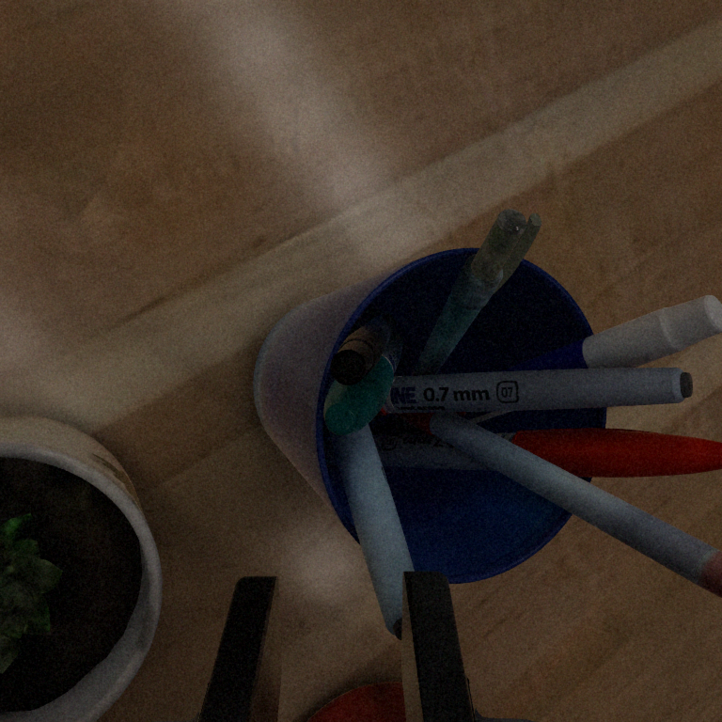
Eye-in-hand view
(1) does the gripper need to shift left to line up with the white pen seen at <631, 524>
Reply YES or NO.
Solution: NO
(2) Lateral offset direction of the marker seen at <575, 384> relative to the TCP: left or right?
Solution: For the marker seen at <575, 384>, it's right.
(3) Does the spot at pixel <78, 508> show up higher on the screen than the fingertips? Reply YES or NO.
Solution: YES.
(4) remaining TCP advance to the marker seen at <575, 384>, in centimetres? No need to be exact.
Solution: The marker seen at <575, 384> is 5 centimetres ahead.
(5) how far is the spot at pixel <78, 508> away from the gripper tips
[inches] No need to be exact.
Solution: About 4 inches from the spot at pixel <78, 508>.
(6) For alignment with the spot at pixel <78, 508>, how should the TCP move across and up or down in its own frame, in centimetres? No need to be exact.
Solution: The in-plane displacement from the gripper axis to the spot at pixel <78, 508> amounts to 7 centimetres left and 2 centimetres down.
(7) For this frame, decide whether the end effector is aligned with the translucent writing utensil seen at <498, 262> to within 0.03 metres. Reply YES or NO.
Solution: NO
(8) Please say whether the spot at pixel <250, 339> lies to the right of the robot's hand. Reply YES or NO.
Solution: NO
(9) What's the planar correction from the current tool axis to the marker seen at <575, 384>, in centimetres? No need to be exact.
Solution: The gripper should go 5 centimetres right and 2 centimetres up.
